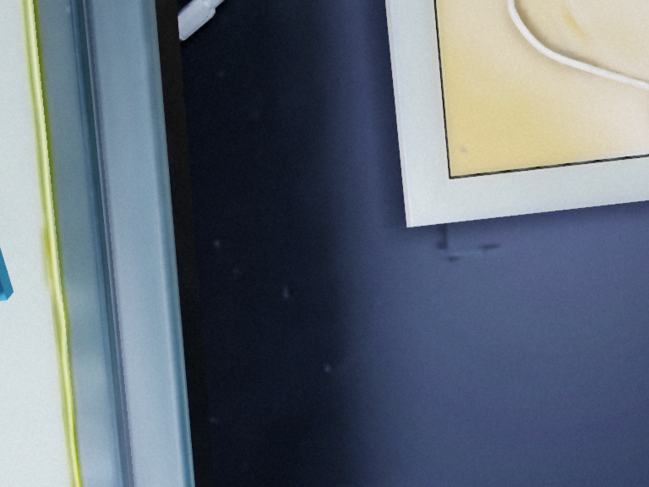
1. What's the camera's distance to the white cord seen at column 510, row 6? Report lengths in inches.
13 in
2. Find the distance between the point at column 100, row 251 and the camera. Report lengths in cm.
31 cm
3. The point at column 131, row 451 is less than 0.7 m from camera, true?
yes
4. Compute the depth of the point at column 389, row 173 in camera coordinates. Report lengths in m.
0.37 m
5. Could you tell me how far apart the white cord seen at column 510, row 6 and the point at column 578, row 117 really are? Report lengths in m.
0.06 m
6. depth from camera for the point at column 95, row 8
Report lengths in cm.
29 cm
